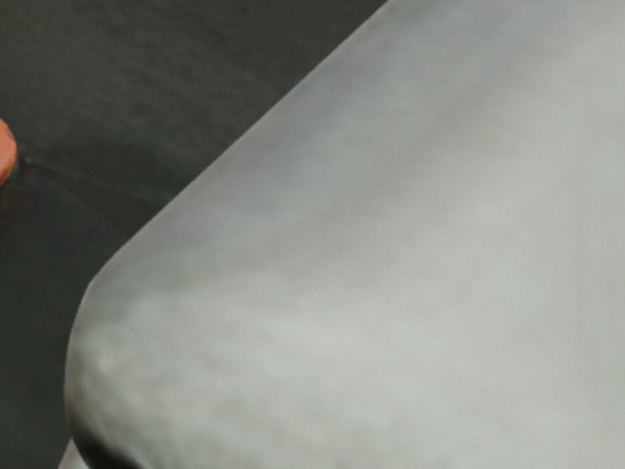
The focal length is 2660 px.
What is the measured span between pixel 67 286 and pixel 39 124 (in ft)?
0.458

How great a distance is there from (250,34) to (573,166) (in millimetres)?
726

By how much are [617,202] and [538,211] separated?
0.135ft

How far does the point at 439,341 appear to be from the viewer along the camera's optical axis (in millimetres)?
1055

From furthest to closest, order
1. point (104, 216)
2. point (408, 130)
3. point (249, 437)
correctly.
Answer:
point (104, 216) → point (408, 130) → point (249, 437)

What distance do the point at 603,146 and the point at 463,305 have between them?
0.137 meters

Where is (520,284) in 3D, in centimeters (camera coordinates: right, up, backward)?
(8.5, -2.1, -109.2)

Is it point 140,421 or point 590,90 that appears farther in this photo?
point 590,90

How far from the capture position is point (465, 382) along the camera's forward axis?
104.4 cm

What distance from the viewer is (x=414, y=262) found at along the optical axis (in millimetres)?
1086

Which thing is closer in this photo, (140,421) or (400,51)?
(140,421)

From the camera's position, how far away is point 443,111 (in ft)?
3.835

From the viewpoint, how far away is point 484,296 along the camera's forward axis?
1.081 metres

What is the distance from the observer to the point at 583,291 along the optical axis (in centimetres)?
110.1

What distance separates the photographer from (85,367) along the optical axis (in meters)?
1.062

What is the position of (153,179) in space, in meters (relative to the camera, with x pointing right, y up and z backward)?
(-0.103, 0.036, -1.725)

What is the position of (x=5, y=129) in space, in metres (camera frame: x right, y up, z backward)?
(-0.195, 0.067, -1.695)

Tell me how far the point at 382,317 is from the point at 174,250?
9.0 cm

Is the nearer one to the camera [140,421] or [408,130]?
[140,421]

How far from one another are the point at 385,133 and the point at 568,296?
115 millimetres

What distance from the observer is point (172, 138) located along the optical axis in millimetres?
1757

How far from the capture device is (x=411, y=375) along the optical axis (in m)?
1.041

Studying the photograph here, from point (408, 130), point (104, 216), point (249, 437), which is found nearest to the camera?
point (249, 437)
